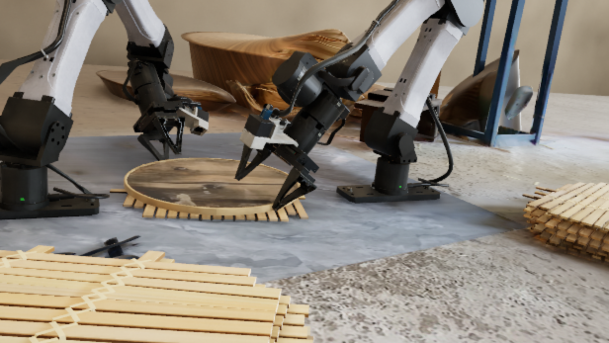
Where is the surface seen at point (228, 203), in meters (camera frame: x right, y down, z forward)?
(-0.120, 0.050, 0.830)

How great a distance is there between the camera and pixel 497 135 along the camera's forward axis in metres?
1.617

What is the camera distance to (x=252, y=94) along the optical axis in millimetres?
1751

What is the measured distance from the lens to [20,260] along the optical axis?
36.8 cm

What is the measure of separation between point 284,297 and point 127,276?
10.6 centimetres

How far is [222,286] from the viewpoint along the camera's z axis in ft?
1.134

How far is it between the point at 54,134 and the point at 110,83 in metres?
1.157

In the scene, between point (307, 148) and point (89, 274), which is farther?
point (307, 148)

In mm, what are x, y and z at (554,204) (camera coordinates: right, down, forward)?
(428, 56, 895)

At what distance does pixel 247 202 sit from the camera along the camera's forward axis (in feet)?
2.767

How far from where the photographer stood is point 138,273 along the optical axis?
35.8 cm

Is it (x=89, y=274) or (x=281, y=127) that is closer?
(x=89, y=274)

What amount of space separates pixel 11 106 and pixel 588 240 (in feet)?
2.860

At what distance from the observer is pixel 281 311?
0.328 metres

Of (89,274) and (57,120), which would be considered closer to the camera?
(89,274)

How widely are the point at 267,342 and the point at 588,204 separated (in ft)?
2.703

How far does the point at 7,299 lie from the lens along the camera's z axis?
0.309 meters
